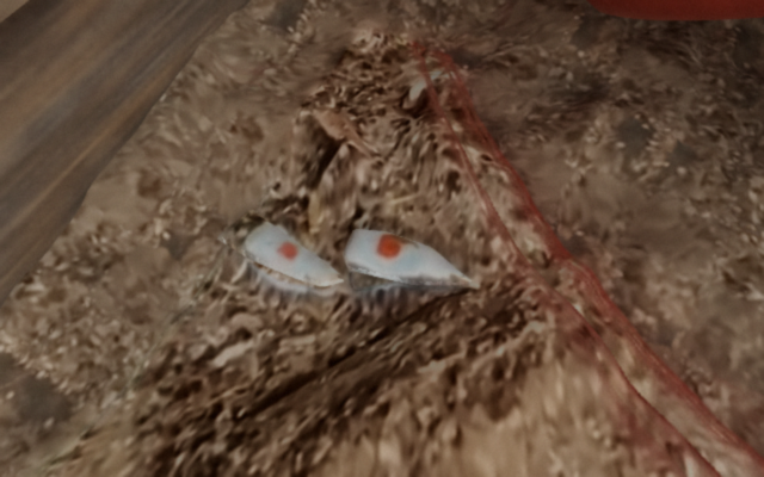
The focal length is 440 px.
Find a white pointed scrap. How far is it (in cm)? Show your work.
Location: (373, 253)
Opposite edges: (346, 245), (463, 273)
Size in the image = √((463 - 346)² + (273 - 245)²) = 120 px
Physical size ≈ 7.8 cm
Distance = focal length · physical size / size in the image = 440 · 7.8 / 120 = 28.6 cm
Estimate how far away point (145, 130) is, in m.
0.321
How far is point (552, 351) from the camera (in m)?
0.240
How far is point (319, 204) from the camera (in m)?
0.322
